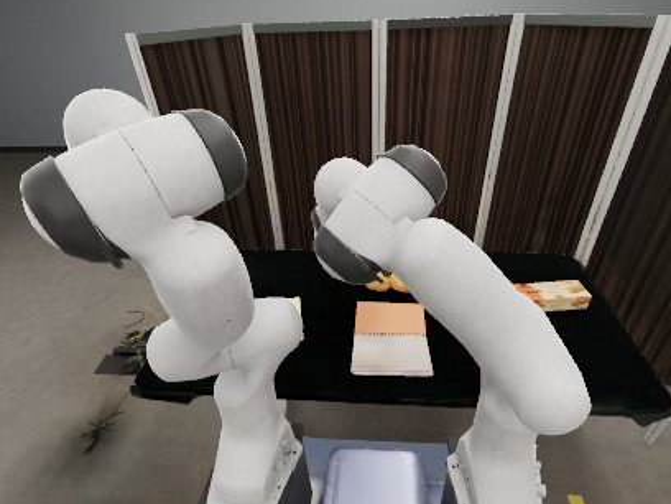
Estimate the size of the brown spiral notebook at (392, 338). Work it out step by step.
True span ≈ 21.0 cm
Endpoints: (353, 338), (425, 339)
Span in the image = √((425 − 353)² + (339 − 338)²) = 72 px
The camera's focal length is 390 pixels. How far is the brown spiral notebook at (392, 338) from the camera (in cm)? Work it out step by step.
Depth = focal length × true span ÷ span in the image = 390 × 21.0 ÷ 72 = 113.8 cm
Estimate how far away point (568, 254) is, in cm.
154.2
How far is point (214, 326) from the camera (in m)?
0.483
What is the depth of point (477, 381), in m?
1.014
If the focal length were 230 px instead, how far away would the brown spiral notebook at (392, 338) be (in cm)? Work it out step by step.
Depth = focal length × true span ÷ span in the image = 230 × 21.0 ÷ 72 = 67.1 cm
